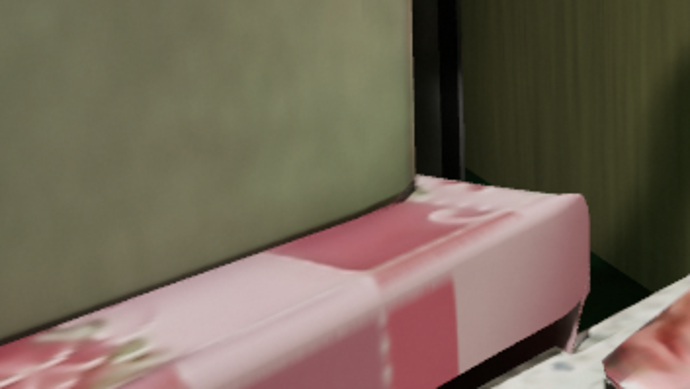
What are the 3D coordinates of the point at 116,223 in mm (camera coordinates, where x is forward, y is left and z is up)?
(453, 71, -9)

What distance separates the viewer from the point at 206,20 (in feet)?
1.50

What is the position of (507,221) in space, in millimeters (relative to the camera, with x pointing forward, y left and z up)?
(494, -56, -10)

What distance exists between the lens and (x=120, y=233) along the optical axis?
1.490 ft

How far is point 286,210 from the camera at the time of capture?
1.614ft

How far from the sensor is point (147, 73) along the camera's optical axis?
448 mm

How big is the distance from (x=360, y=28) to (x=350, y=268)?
8.8 centimetres

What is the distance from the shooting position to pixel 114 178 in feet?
1.47

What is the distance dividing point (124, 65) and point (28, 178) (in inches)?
1.77

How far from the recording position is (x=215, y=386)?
410mm

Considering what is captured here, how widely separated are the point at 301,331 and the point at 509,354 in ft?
0.50

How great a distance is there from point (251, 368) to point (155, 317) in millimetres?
43

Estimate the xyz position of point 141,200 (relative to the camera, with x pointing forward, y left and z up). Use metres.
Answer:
(0.456, 0.064, -0.002)

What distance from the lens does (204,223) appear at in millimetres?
473

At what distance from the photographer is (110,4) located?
1.428 ft

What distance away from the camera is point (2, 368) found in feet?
1.39
